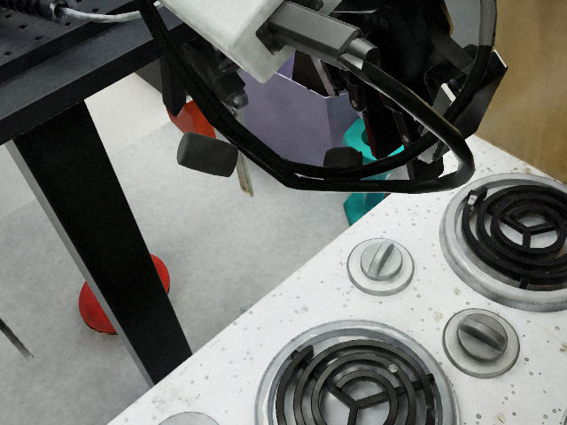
Question: What's the z-distance of the grey cable seen at (99, 18) from the camera?
Answer: 16.8 in

Question: Is the hob knob seen at (389, 263) less than 40 in out from the lens?
Answer: yes

Question: Which of the two, point (524, 126) or point (382, 78), is further from the camera?
Answer: point (524, 126)

Question: Please report the distance between the lens and point (460, 55).
Answer: 9.9 in

Question: I need to know which is nearer the camera, point (488, 331) or point (54, 322).
Answer: point (488, 331)

Question: If I'm looking through this camera, how far away is point (353, 88)?
Answer: 13.0 in

Question: What's the range from the camera to point (432, 285)?
Answer: 17.9 in

